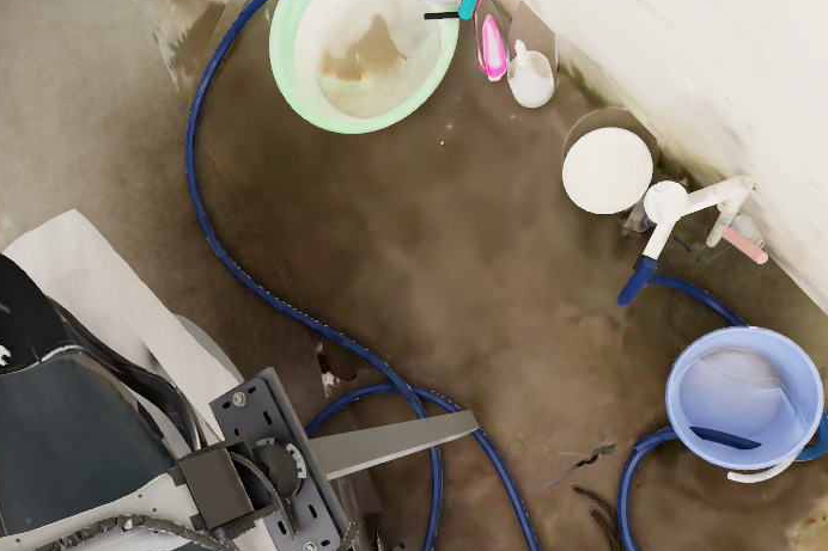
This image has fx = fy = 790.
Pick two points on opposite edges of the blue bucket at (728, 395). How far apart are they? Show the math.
True size ≈ 25.5 cm
Edge pixels: (700, 456), (788, 339)
Size in the image = √((788 - 700)² + (456 - 339)²) = 146 px
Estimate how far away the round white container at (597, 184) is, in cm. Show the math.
True size ≈ 18.1 cm
Edge pixels: (562, 170), (652, 170)
Size in the image = 652 - 562 = 90 px
Distance from the camera = focal length · true size / size in the image = 790 · 18.1 / 90 = 158.9 cm
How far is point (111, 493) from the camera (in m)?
1.146
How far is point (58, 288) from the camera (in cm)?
134.1
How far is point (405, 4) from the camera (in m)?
1.837
